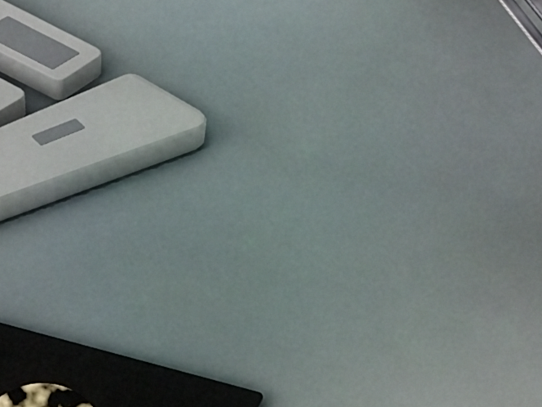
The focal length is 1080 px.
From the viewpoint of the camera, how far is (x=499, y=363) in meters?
0.510

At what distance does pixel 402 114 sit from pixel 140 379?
234 mm

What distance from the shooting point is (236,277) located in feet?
1.715

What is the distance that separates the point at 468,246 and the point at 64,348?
214 millimetres

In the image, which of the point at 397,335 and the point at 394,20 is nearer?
the point at 397,335

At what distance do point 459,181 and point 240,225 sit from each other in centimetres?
12.6

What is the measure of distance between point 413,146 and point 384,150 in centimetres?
1.7

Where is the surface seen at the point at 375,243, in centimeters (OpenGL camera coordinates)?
(5.3, -2.0, -54.9)

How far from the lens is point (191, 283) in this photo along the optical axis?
517 mm

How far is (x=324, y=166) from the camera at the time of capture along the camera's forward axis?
58.0 cm

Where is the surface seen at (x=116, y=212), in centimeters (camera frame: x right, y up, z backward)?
(-7.8, -0.4, -54.0)

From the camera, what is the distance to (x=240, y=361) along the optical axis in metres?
0.491

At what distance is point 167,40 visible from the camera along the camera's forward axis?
631 mm

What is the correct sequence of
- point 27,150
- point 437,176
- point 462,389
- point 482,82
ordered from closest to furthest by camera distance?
point 462,389 → point 27,150 → point 437,176 → point 482,82

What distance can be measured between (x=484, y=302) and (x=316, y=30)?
21.1 centimetres

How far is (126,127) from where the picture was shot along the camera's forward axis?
552mm

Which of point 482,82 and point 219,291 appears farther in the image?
point 482,82

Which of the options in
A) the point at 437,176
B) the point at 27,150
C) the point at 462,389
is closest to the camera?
the point at 462,389

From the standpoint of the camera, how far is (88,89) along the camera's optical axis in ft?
1.954

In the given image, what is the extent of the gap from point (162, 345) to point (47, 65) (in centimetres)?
17.9

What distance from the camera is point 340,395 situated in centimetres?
48.6

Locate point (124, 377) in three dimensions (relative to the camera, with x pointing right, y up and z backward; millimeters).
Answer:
(-64, -76, -470)

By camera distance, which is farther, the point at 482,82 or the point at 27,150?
the point at 482,82
